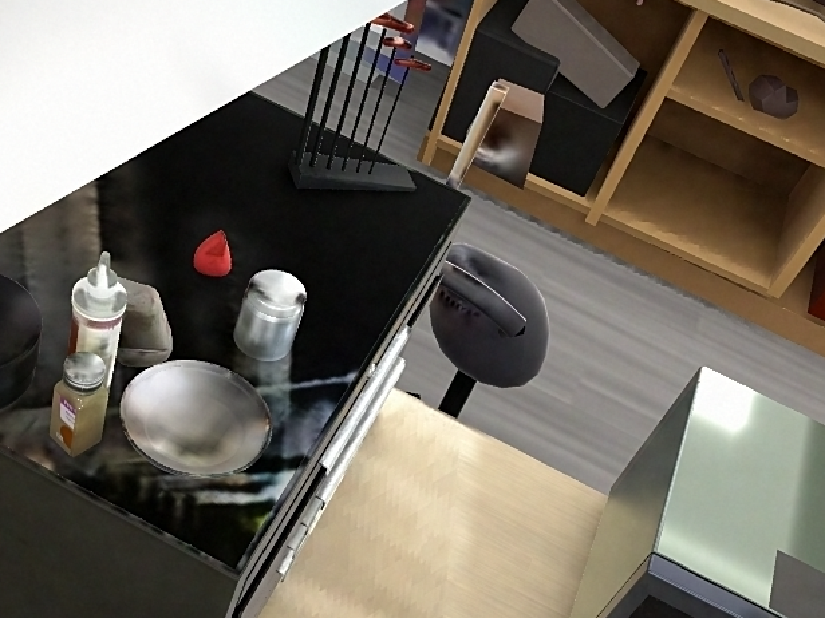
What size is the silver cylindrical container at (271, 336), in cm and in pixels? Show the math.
Real size ~ 9.1 cm
Edges: (255, 358), (284, 271)
Size in pixels = sqrt((284 - 255)**2 + (358 - 271)**2) = 92 px
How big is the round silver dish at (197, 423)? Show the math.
Real size ~ 13.9 cm
Edges: (120, 419), (271, 419)
Size in pixels = 271 - 120 = 151 px
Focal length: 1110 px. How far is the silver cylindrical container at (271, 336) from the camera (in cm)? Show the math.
Distance = focal length * real size / size in pixels = 1110 * 9.1 / 92 = 109.8 cm
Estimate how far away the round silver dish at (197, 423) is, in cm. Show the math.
Distance = focal length * real size / size in pixels = 1110 * 13.9 / 151 = 102.2 cm
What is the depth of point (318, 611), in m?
1.424
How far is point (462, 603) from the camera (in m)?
1.489
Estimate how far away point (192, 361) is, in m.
1.052
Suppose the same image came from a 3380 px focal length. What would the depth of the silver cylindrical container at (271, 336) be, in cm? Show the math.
Distance = focal length * real size / size in pixels = 3380 * 9.1 / 92 = 334.3 cm
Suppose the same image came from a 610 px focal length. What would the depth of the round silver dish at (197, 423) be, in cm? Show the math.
Distance = focal length * real size / size in pixels = 610 * 13.9 / 151 = 56.2 cm
